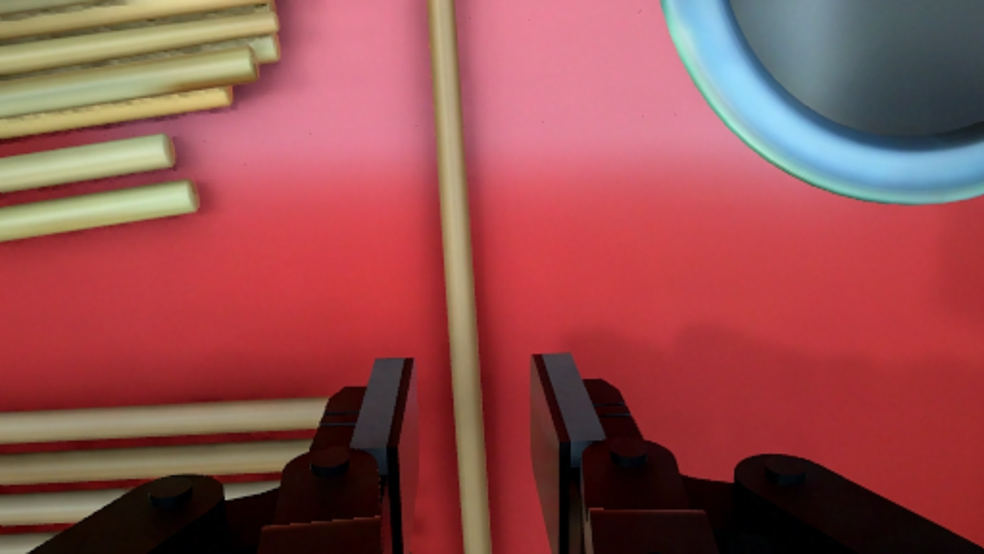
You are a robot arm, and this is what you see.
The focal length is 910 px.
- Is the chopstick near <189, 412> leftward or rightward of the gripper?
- left
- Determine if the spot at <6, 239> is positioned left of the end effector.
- yep
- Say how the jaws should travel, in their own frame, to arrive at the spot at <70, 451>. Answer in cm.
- left 9 cm, down 3 cm, forward 5 cm
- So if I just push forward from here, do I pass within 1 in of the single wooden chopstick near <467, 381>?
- yep
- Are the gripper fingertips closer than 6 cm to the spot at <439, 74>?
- nope
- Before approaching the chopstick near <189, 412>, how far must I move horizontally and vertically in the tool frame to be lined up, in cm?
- left 6 cm, down 2 cm
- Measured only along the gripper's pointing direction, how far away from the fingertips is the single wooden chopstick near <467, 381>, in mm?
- 52 mm
